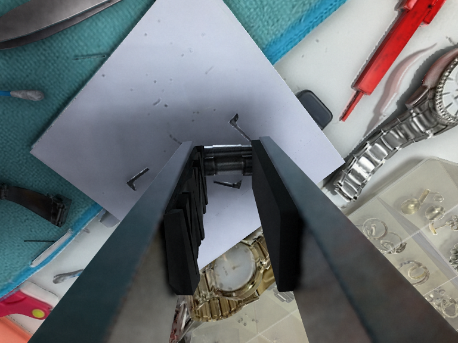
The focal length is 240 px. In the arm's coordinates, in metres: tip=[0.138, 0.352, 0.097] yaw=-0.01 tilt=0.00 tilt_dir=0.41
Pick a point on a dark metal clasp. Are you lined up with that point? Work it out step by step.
Dark metal clasp: pixel (52, 203)
Going straight down, the gripper lands at: (226, 139)
Error right in the image ≈ -0.104 m
Error up in the image ≈ -0.033 m
Image right, in the arm's axes = (cos(yaw), sin(yaw)) = (cos(-0.01), sin(-0.01)) = (1.000, -0.010)
Image up, in the arm's axes = (-sin(yaw), cos(yaw)) = (0.010, 1.000)
Move = error right × image right + error up × image up = -0.104 × (1.000, -0.010) + (-0.033) × (0.010, 1.000) = (-0.104, -0.032) m
Target = tip + move = (0.138, 0.352) + (-0.104, -0.032) = (0.034, 0.320) m
Distance to move = √((-0.104)² + (-0.032)²) = 0.109 m
Lined up (within 0.02 m)? 0.109 ≥ 0.02, so no
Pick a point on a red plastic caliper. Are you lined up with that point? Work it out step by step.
Red plastic caliper: pixel (377, 69)
Going straight down, the gripper lands at: (226, 139)
Error right in the image ≈ 0.077 m
Error up in the image ≈ 0.029 m
Image right, in the arm's axes = (cos(yaw), sin(yaw)) = (cos(-0.01), sin(-0.01)) = (1.000, -0.010)
Image up, in the arm's axes = (-sin(yaw), cos(yaw)) = (0.010, 1.000)
Move = error right × image right + error up × image up = 0.077 × (1.000, -0.010) + 0.029 × (0.010, 1.000) = (0.077, 0.028) m
Target = tip + move = (0.138, 0.352) + (0.077, 0.028) = (0.215, 0.380) m
Distance to move = √(0.077² + 0.028²) = 0.082 m
Lined up (within 0.02 m)? 0.082 ≥ 0.02, so no
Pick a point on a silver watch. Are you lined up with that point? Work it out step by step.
Silver watch: pixel (440, 114)
Going straight down, the gripper lands at: (226, 139)
Error right in the image ≈ 0.108 m
Error up in the image ≈ 0.006 m
Image right, in the arm's axes = (cos(yaw), sin(yaw)) = (cos(-0.01), sin(-0.01)) = (1.000, -0.010)
Image up, in the arm's axes = (-sin(yaw), cos(yaw)) = (0.010, 1.000)
Move = error right × image right + error up × image up = 0.108 × (1.000, -0.010) + 0.006 × (0.010, 1.000) = (0.108, 0.005) m
Target = tip + move = (0.138, 0.352) + (0.108, 0.005) = (0.246, 0.357) m
Distance to move = √(0.108² + 0.005²) = 0.108 m
Lined up (within 0.02 m)? 0.108 ≥ 0.02, so no
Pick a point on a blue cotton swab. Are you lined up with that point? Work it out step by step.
Blue cotton swab: pixel (28, 94)
Going straight down, the gripper lands at: (226, 139)
Error right in the image ≈ -0.093 m
Error up in the image ≈ 0.027 m
Image right, in the arm's axes = (cos(yaw), sin(yaw)) = (cos(-0.01), sin(-0.01)) = (1.000, -0.010)
Image up, in the arm's axes = (-sin(yaw), cos(yaw)) = (0.010, 1.000)
Move = error right × image right + error up × image up = -0.093 × (1.000, -0.010) + 0.027 × (0.010, 1.000) = (-0.093, 0.028) m
Target = tip + move = (0.138, 0.352) + (-0.093, 0.028) = (0.045, 0.380) m
Distance to move = √((-0.093)² + 0.028²) = 0.097 m
Lined up (within 0.02 m)? 0.097 ≥ 0.02, so no
